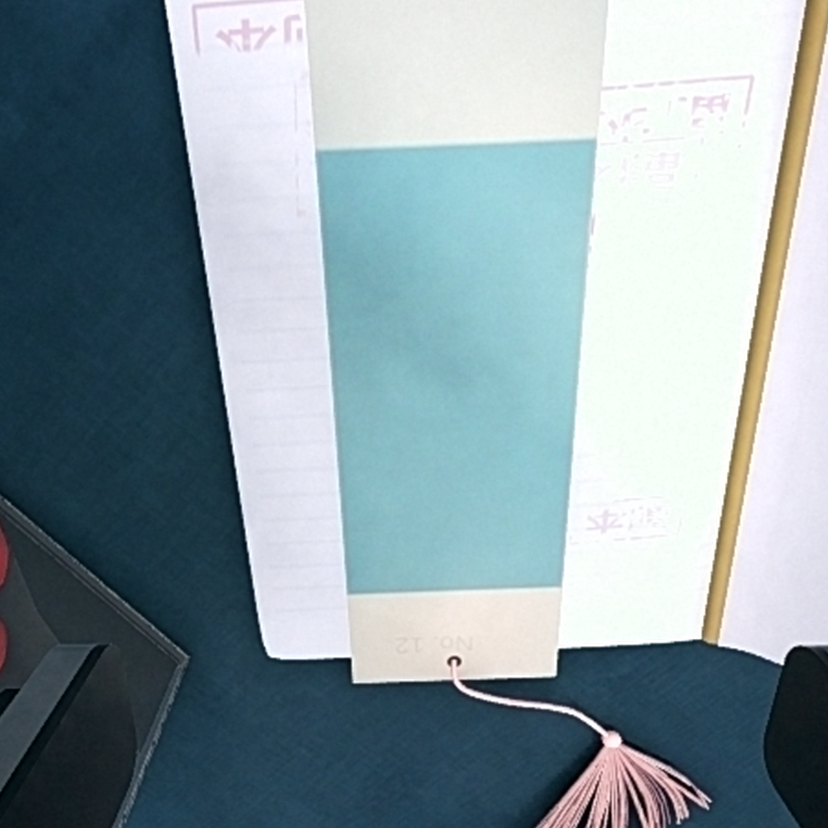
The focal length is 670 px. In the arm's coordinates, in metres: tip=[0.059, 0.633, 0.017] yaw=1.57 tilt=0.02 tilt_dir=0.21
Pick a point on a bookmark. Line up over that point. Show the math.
Bookmark: at (411, 211)
Going straight down, the gripper lands at: (414, 428)
Gap right in the picture ≈ -0.002 m
Gap up in the picture ≈ 0.056 m
Picture right, in the arm's axes = (cos(yaw), sin(yaw)) = (cos(1.57), sin(1.57)) = (0.001, 1.000)
Picture up, in the arm's axes = (-sin(yaw), cos(yaw)) = (-1.000, 0.001)
Move = gap right × picture right + gap up × picture up = -0.002 × (0.001, 1.000) + 0.056 × (-1.000, 0.001) = (-0.056, -0.002) m
Goal = tip + move = (0.059, 0.633) + (-0.056, -0.002) = (0.003, 0.631) m
Length of the move = √((-0.056)² + (-0.002)²) = 0.056 m
Already lined up (within 0.02 m)? 0.056 ≥ 0.02, so no
